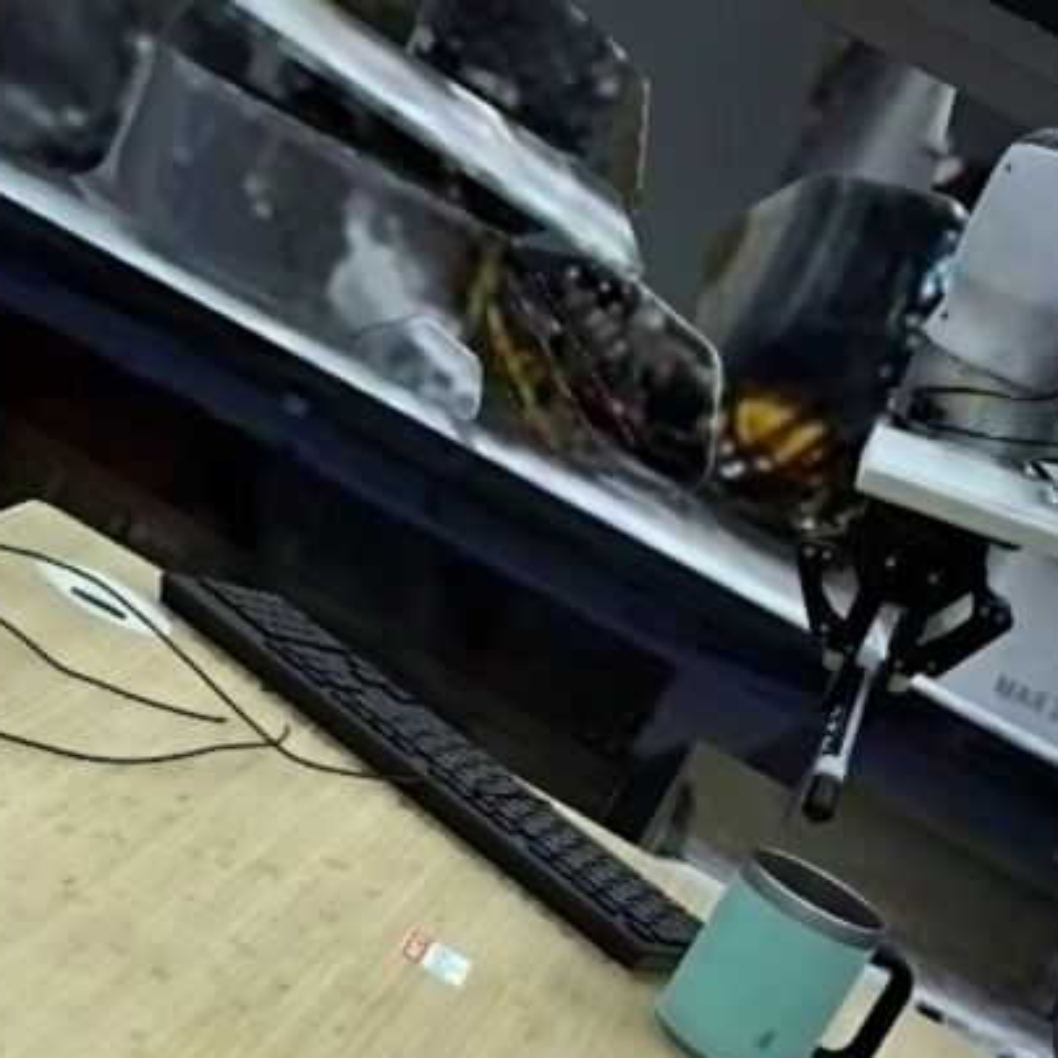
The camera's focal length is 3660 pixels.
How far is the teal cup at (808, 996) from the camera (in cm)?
219.9
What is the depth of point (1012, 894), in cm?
277.8
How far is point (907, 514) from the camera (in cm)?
205.3
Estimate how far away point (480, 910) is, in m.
2.130
